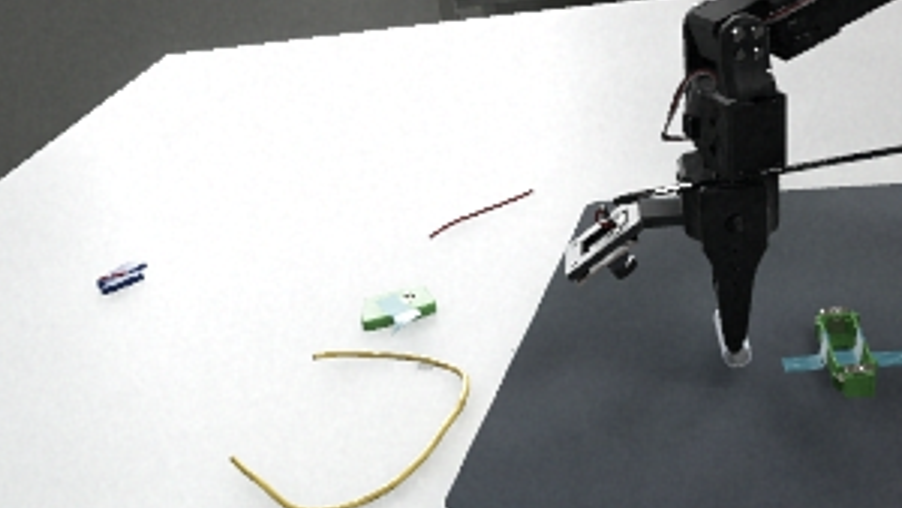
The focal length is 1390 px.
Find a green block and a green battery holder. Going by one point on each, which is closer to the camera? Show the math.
Green block: pixel (395, 302), depth ~ 89.7 cm
Green battery holder: pixel (840, 329), depth ~ 76.2 cm
Depths: 76.2 < 89.7
Closer: green battery holder
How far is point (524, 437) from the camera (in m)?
0.725
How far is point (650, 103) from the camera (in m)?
1.228
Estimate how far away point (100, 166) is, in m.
1.338
